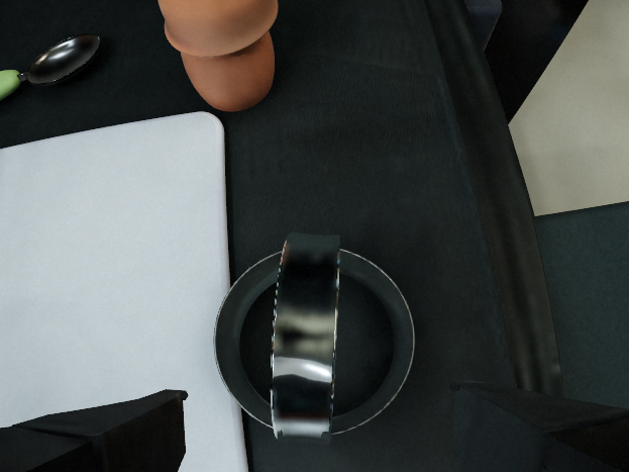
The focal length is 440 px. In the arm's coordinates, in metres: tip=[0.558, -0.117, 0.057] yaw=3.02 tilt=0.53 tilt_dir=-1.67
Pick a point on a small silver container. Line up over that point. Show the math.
Small silver container: at (309, 421)
Where the gripper would land: (318, 405)
Error right in the image ≈ -0.002 m
Error up in the image ≈ -0.004 m
Image right, in the arm's axes = (cos(yaw), sin(yaw)) = (cos(3.02), sin(3.02)) = (-0.993, 0.121)
Image up, in the arm's axes = (-sin(yaw), cos(yaw)) = (-0.121, -0.993)
Move = error right × image right + error up × image up = -0.002 × (-0.993, 0.121) + (-0.004) × (-0.121, -0.993) = (0.002, 0.004) m
Goal = tip + move = (0.558, -0.117) + (0.002, 0.004) = (0.560, -0.113) m
Distance to move = √(0.002² + 0.004²) = 0.004 m
Already lined up (within 0.02 m)? 0.004 < 0.02, so yes
